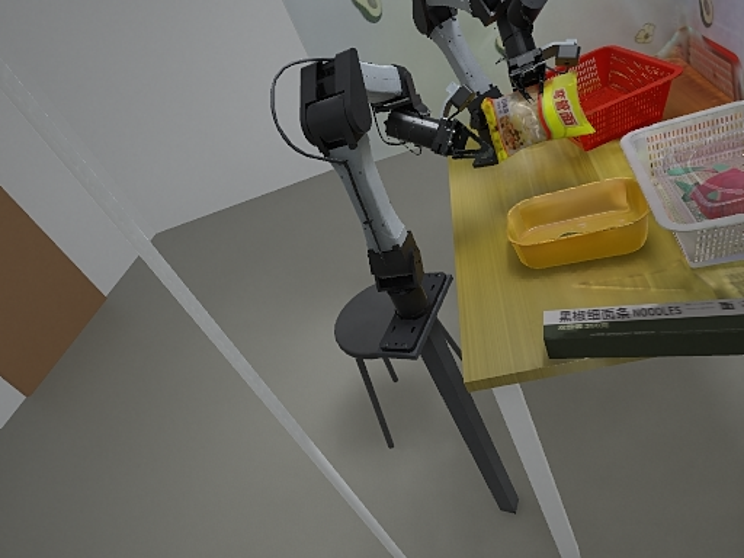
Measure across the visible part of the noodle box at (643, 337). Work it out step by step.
True span ≈ 7.5 cm
Edges: (643, 305), (644, 357)
Apparent span = sqrt((644 - 643)^2 + (357 - 305)^2) = 52 px
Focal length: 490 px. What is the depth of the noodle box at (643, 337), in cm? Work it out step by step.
Depth = focal length * true span / apparent span = 490 * 7.5 / 52 = 70.7 cm
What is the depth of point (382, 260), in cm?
84.9
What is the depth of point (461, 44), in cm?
119.0
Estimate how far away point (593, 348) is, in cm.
68.0
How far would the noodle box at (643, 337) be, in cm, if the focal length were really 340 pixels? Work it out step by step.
Depth = focal length * true span / apparent span = 340 * 7.5 / 52 = 49.0 cm
